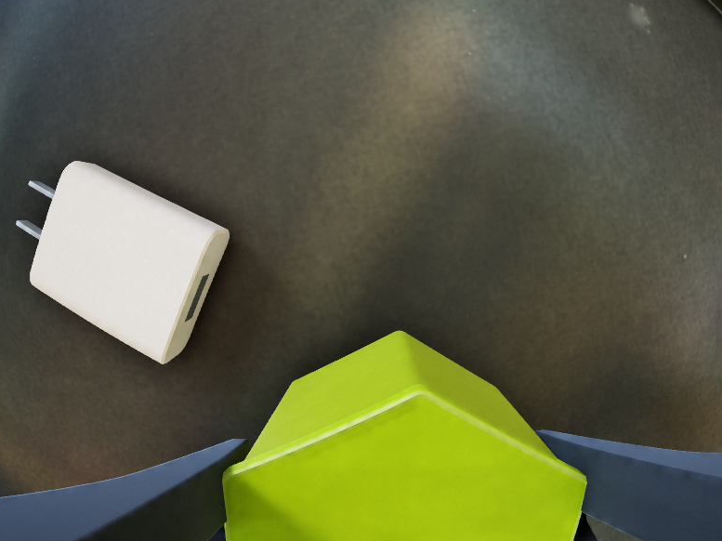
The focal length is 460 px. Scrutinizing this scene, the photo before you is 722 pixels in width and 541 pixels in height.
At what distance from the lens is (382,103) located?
4.37 inches

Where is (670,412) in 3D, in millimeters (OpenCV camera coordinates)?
(99, 47, 122)

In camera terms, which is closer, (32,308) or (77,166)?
(77,166)

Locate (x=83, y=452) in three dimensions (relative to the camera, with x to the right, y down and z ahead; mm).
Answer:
(-88, 60, 123)

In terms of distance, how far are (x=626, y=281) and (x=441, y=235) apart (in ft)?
0.185

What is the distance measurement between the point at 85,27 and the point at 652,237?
0.178 m

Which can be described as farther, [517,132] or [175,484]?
[517,132]

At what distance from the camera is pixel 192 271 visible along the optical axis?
9.8cm

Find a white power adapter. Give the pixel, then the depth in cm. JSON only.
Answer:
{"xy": [116, 272], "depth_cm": 9.8}

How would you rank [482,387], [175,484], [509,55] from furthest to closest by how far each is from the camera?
1. [509,55]
2. [482,387]
3. [175,484]

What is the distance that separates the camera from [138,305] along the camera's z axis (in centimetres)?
9.9

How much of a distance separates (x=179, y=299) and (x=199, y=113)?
0.161 feet

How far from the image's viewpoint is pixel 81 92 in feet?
0.360

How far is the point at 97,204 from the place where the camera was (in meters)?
0.096

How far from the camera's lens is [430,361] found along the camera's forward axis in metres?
0.080

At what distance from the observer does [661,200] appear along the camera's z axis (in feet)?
0.374

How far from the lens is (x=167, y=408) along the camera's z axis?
0.120 meters
